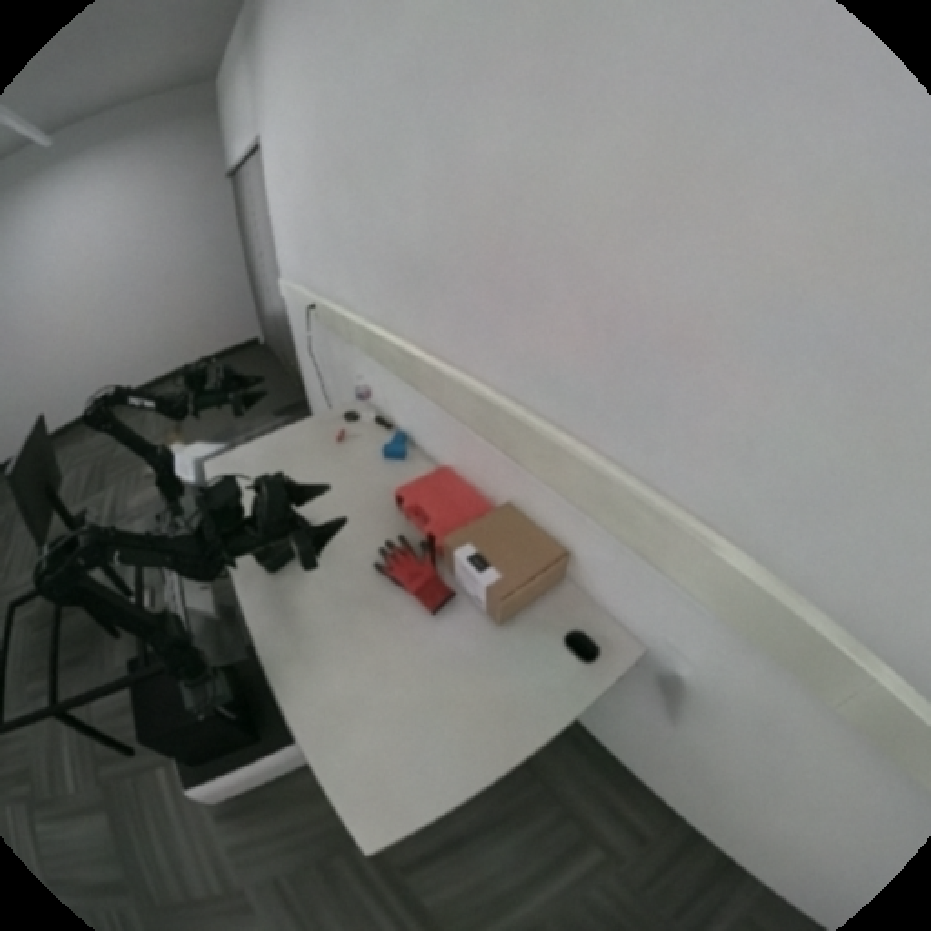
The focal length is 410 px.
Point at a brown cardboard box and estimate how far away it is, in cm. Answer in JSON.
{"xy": [506, 544], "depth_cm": 99.6}
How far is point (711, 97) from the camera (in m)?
0.295
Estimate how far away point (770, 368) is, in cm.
42.4
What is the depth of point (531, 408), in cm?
88.4
